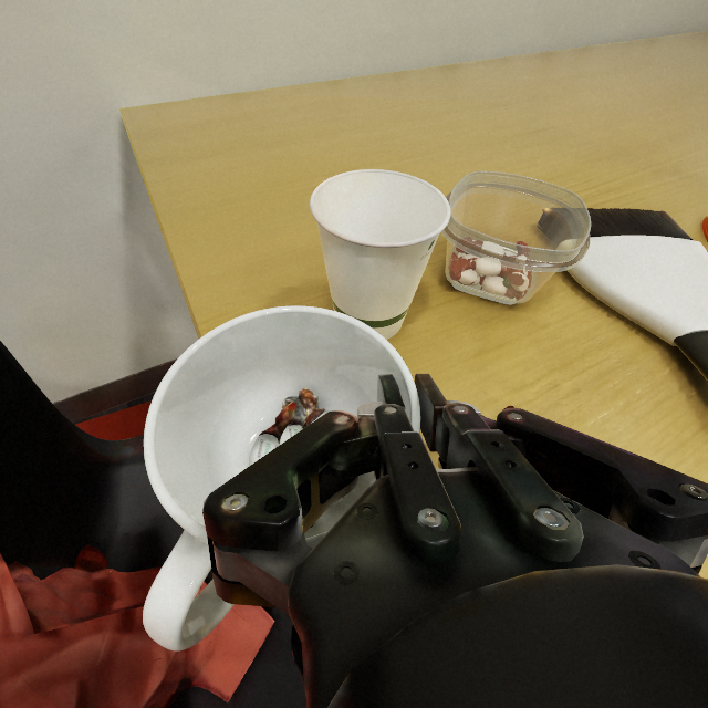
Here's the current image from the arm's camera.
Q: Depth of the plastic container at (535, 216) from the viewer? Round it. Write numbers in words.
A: thirty-two centimetres
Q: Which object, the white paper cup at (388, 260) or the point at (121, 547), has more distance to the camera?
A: the point at (121, 547)
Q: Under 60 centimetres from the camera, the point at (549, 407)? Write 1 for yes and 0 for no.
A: 1
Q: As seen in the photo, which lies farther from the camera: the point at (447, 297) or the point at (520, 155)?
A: the point at (520, 155)
